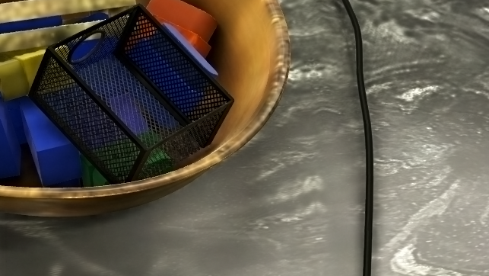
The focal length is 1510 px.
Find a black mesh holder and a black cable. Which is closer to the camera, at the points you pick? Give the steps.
Black mesh holder: at (135, 171), depth ≈ 111.0 cm
Black cable: at (364, 109), depth ≈ 124.7 cm
Compare the depths: 111.0 < 124.7
Answer: black mesh holder
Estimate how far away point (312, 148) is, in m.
1.238
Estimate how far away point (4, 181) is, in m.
1.193
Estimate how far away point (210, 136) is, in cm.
118.5
